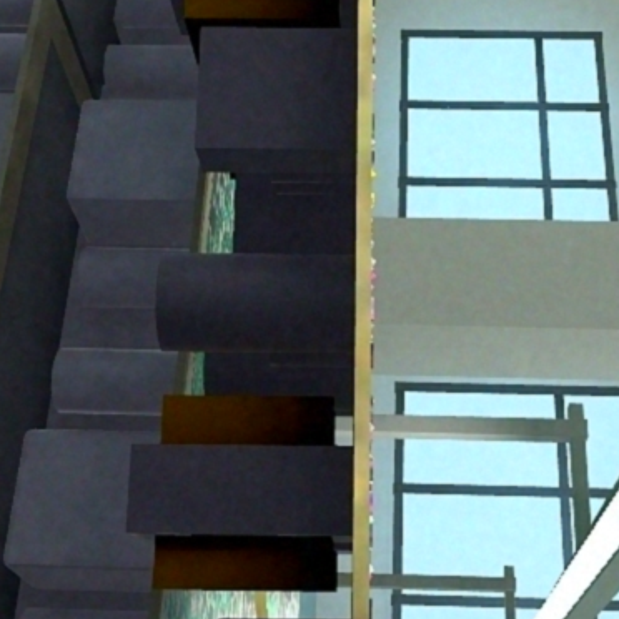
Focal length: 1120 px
Estimate the camera's range to pixel (12,50).
Answer:
23.9 centimetres
Report the depth difference of pixel (143,238) with respect to pixel (313,481).
Answer:
11.0 centimetres
I'm wondering how far pixel (12,50) is from pixel (277,559).
Answer:
15.1 centimetres
depth of pixel (277,559)
Answer:
12.7 centimetres
Compute the depth of pixel (193,102) in camera coordinates.
Answer:
23.3 centimetres
I need to know which of pixel (52,543) and pixel (90,203) is farther from the camera.
Answer:
pixel (90,203)
Pixel (52,543) is how far from pixel (90,203)?
Answer:
6.9 centimetres
